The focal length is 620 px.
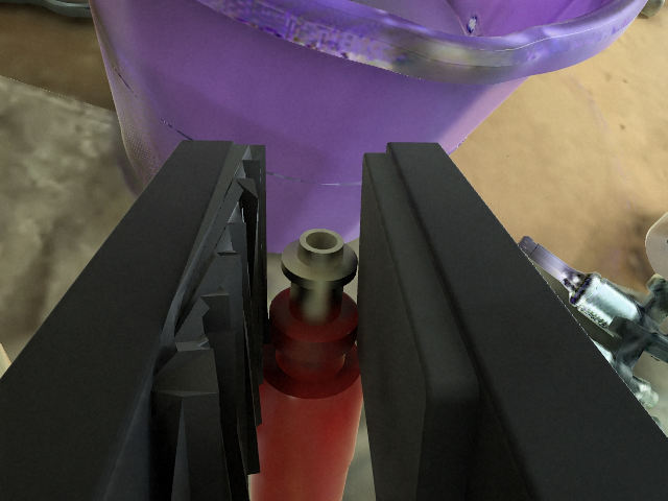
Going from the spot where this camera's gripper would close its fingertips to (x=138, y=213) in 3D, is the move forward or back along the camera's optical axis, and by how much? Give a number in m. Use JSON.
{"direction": "back", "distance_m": 0.027}

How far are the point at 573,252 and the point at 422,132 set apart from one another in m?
0.15

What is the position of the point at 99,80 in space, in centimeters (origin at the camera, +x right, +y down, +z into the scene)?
(-9.9, -7.2, 26.3)

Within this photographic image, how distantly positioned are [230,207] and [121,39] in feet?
0.43

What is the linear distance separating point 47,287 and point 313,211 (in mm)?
96

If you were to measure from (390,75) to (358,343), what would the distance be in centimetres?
7.7

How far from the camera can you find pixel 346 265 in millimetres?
77

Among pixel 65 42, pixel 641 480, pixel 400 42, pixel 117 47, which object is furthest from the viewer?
pixel 65 42

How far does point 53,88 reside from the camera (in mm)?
255

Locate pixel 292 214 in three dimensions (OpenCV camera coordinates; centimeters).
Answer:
(-1.4, -1.2, 20.6)

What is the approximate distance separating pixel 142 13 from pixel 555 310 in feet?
0.44

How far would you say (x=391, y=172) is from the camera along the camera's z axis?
0.07 metres

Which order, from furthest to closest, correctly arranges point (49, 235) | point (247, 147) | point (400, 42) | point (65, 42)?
point (65, 42), point (49, 235), point (400, 42), point (247, 147)

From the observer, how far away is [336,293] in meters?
0.08

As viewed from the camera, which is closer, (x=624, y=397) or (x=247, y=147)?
(x=624, y=397)

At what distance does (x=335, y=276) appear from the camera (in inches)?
2.94

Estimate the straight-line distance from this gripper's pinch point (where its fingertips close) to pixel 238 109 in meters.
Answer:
0.09

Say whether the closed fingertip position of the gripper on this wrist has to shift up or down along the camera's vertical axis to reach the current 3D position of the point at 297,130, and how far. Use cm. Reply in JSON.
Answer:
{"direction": "up", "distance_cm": 3.1}

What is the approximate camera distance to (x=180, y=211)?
2.15 inches

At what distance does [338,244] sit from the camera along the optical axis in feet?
0.25

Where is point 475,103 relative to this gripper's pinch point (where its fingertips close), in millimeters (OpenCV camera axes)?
(40, -39, 82)

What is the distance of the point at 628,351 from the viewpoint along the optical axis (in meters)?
0.24

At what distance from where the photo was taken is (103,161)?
0.24 meters

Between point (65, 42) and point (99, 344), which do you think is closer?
point (99, 344)

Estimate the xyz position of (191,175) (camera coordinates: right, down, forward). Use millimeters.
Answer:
(-14, -8, 63)

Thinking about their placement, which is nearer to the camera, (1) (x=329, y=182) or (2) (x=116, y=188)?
(1) (x=329, y=182)

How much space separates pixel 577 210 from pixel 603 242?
20mm
